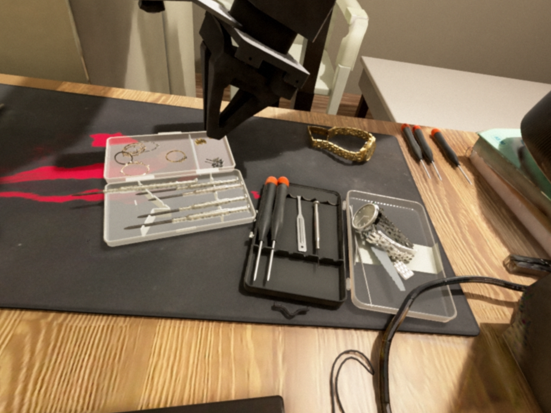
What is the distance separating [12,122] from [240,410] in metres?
0.350

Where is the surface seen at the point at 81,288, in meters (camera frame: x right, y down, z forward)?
(-0.128, 0.055, 0.214)

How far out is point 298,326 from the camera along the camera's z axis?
0.715ft

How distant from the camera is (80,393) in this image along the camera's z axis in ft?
0.573

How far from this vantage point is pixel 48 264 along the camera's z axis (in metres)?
0.223

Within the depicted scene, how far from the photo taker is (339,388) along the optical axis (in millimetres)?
193

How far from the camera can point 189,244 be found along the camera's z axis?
25.1 cm

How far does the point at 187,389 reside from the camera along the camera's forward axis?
0.183 meters

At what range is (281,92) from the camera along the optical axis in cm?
27.0

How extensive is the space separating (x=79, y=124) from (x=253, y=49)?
221mm

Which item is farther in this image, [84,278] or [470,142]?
[470,142]

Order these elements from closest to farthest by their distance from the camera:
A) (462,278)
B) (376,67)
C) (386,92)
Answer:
(462,278)
(386,92)
(376,67)

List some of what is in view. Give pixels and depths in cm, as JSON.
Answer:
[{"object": "gold wristwatch", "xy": [368, 151], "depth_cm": 35.3}, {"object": "black power cable", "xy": [386, 410], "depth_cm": 18.2}, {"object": "silver wristwatch", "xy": [367, 224], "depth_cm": 26.4}]

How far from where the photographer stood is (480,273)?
27.4cm

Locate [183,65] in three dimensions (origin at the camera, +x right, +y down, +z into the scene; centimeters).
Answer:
(-31.5, -48.2, 111.3)

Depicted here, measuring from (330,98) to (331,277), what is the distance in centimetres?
123.9

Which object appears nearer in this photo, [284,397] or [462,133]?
[284,397]

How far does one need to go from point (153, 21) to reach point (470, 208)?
765 millimetres
